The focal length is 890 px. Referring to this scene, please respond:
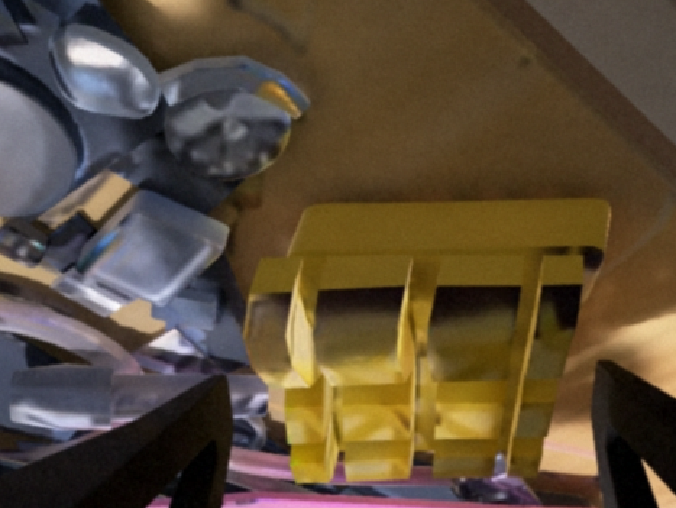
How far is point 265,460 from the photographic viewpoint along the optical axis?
0.725ft

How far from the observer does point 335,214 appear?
0.542ft

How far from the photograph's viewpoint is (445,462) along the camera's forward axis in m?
0.19

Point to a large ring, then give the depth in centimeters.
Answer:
(25, 323), 18.9 centimeters

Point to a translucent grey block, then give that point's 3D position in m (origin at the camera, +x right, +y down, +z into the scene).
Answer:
[142,251], at (-0.036, 0.000, 0.169)

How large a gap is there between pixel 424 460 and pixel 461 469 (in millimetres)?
41

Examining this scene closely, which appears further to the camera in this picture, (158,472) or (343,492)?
(343,492)

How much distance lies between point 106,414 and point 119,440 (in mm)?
58

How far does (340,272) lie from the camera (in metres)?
0.15

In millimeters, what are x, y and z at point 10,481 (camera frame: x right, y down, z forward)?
(-44, 31, 122)

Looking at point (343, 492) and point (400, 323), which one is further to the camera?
point (343, 492)

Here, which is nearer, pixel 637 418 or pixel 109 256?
pixel 637 418

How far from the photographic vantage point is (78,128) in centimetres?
15.6

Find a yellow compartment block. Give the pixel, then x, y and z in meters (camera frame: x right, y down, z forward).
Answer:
(374, 322), at (0.006, 0.012, 0.154)

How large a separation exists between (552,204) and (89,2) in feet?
0.28

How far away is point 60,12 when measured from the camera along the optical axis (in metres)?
0.14

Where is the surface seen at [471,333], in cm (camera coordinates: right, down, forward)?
(2.4, 1.4, 15.6)

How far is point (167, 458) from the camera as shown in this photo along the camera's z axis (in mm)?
145

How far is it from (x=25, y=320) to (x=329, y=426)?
6.7 cm

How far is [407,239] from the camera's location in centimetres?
16.0
